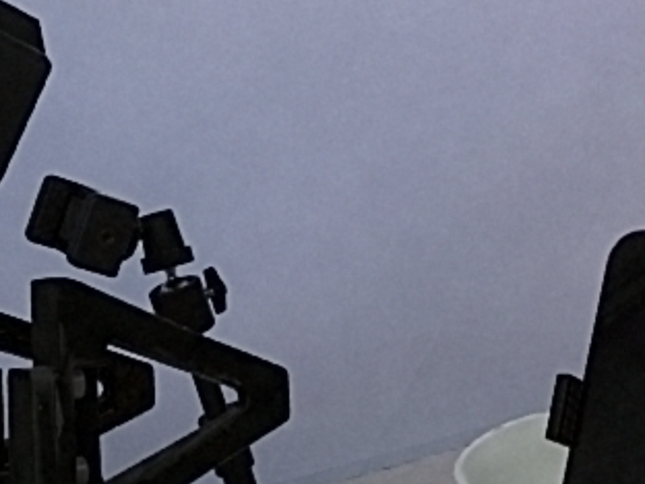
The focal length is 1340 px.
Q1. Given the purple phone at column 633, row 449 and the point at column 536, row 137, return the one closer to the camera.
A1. purple phone at column 633, row 449

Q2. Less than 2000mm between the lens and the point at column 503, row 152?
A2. yes

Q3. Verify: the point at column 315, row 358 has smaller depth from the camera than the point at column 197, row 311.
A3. no

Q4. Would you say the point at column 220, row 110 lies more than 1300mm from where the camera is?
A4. no

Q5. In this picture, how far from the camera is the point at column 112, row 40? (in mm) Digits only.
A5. 905

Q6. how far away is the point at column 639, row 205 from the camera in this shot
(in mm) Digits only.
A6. 929

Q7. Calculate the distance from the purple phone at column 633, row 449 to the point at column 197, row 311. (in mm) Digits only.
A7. 262

